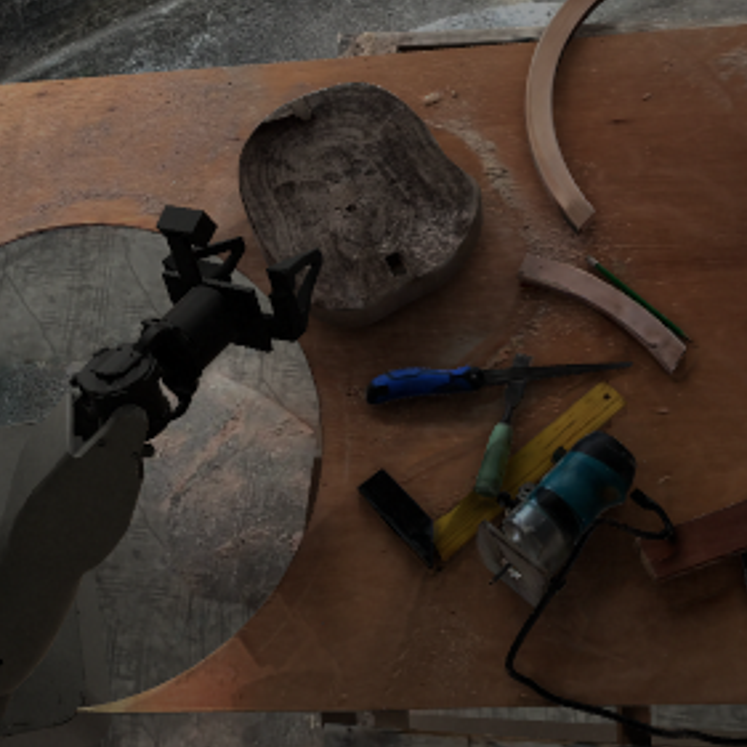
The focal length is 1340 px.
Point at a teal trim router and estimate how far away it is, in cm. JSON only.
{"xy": [530, 522], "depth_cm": 139.9}
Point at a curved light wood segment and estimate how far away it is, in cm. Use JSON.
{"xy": [580, 291], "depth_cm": 158.4}
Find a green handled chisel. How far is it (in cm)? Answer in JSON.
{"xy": [487, 477], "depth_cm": 147.3}
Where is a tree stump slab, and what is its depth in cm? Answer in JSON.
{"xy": [389, 176], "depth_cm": 165.1}
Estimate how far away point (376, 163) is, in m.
1.663
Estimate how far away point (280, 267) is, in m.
1.130
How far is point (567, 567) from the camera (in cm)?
131.0
